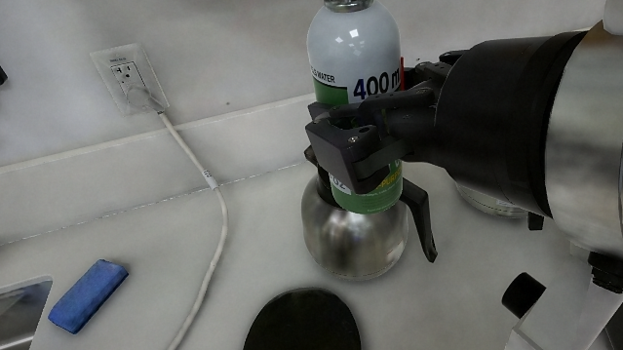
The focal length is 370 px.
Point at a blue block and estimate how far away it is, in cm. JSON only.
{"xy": [94, 283], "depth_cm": 56.4}
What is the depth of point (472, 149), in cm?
15.0
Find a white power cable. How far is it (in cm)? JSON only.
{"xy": [188, 151], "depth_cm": 63.7}
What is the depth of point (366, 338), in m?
0.485
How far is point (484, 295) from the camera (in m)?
0.515
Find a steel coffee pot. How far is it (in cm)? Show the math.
Position in the image: (352, 239)
Endpoints: (302, 226), (430, 226)
Apparent span = 430 - 302 = 128 px
Real span ≈ 18.0 cm
Depth = focal length × real span / apparent span = 370 × 18.0 / 128 = 52.0 cm
